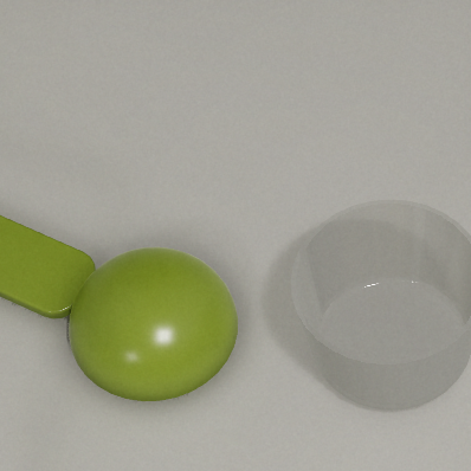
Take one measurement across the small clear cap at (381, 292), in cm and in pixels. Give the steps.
Actual size ≈ 4.0 cm
Opposite edges: (381, 200), (381, 409)
Apparent size = 409 − 200 = 209 px
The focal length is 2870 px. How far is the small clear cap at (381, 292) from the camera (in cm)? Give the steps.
Depth = focal length × actual size ÷ apparent size = 2870 × 4.0 ÷ 209 = 54.9 cm
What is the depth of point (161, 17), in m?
0.615
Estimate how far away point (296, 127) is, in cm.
59.5
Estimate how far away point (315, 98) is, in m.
0.598
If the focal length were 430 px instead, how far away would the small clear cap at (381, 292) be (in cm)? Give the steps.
Depth = focal length × actual size ÷ apparent size = 430 × 4.0 ÷ 209 = 8.2 cm
